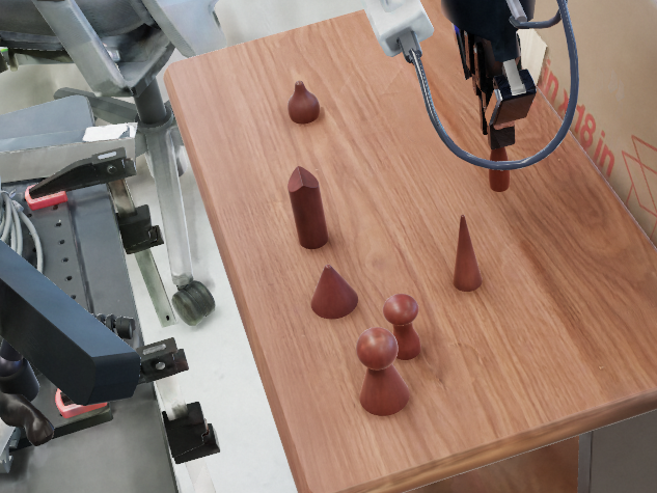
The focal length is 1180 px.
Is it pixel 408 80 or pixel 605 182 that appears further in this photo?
pixel 408 80

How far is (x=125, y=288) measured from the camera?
1.060 m

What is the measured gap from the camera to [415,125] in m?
1.147

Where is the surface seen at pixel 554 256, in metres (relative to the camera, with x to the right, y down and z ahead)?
(0.191, 0.009, 0.997)

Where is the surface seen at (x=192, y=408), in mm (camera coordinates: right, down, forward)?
(-116, 138, 1007)

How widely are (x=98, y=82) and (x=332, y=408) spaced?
1.015 meters

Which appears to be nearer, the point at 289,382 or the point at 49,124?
the point at 289,382

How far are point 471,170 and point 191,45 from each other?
775mm

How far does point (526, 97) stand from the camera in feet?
2.908

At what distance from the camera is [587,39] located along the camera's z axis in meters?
1.090

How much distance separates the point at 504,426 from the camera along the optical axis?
0.881 metres

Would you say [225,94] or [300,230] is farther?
[225,94]

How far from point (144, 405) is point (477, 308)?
0.283 metres

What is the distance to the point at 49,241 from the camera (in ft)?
3.610

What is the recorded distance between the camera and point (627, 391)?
0.888 meters

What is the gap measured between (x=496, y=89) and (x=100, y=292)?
0.407m

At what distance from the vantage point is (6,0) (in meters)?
1.792
